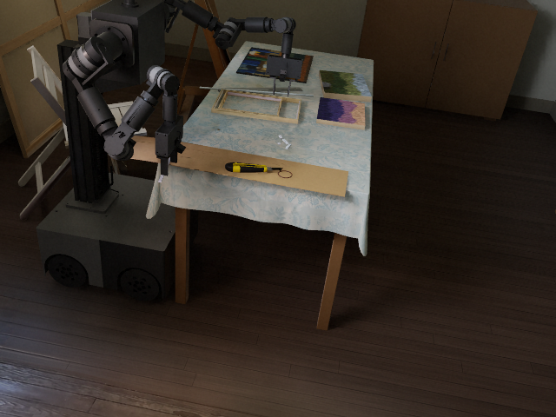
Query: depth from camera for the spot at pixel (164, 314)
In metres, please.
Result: Approx. 2.48 metres.
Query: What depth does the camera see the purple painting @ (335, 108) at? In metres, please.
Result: Approx. 2.62 metres.
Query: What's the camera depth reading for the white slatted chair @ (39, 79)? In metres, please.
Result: Approx. 2.55 metres.
